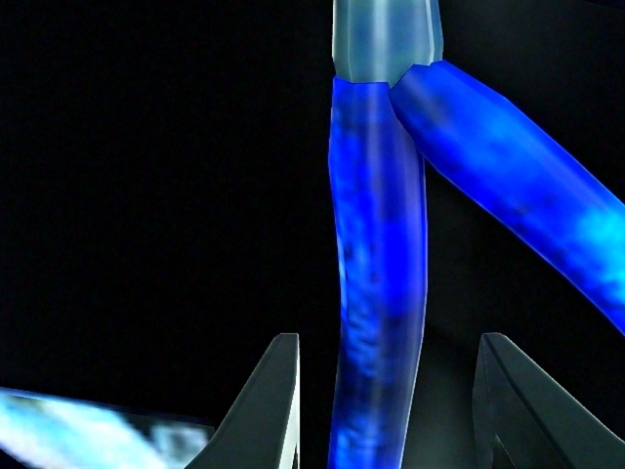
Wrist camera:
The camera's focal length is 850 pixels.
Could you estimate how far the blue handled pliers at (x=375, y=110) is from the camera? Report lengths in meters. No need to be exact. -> About 0.11 meters.
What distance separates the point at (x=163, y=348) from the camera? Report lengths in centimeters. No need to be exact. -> Looks like 15 centimeters.
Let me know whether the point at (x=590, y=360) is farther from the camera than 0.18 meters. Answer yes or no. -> no
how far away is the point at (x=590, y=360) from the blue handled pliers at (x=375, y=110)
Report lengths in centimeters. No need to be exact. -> Approximately 6 centimeters.
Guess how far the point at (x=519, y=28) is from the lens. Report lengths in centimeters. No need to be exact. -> The depth is 11 centimeters.
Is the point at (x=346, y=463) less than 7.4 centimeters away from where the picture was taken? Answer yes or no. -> no
